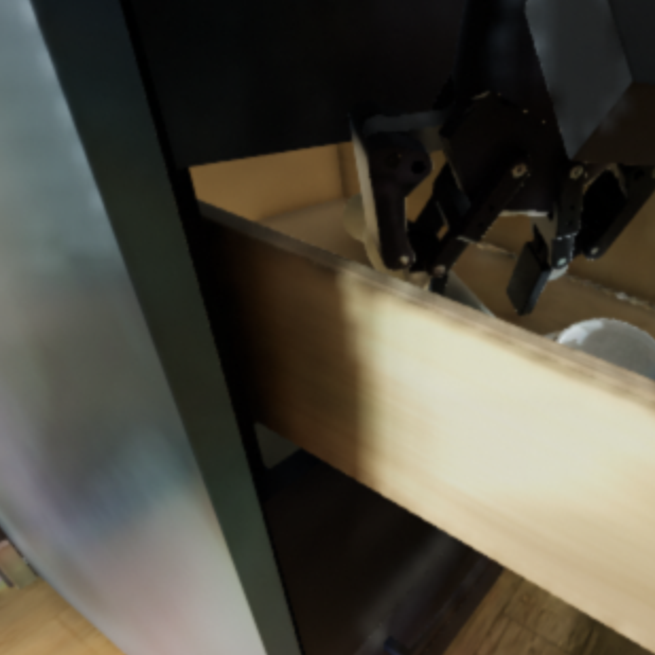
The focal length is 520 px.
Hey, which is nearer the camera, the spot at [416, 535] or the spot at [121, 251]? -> Looks like the spot at [121, 251].
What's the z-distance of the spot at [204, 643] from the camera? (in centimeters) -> Approximately 42.1cm.
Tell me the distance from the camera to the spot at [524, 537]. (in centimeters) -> Roughly 17.6cm from the viewpoint.
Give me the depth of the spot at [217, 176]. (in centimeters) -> I'd say 46.9cm.
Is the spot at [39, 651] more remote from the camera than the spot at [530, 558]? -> Yep.
